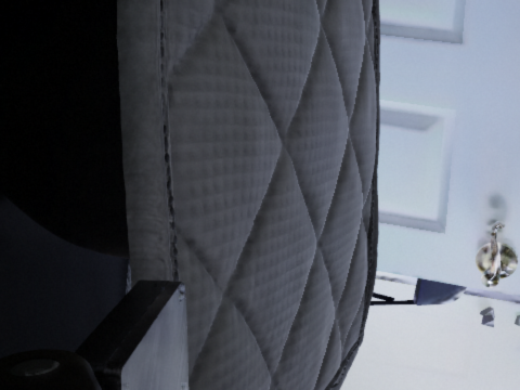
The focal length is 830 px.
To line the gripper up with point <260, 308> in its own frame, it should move 0.03 metres left and 0.03 metres down.
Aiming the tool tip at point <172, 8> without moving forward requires 0.04 metres left and 0.06 metres up.
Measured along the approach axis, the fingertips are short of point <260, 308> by 0.10 metres.
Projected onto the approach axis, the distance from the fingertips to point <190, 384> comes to 0.06 metres.
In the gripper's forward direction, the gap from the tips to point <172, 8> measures 0.06 metres.
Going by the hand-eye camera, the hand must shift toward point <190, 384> down.
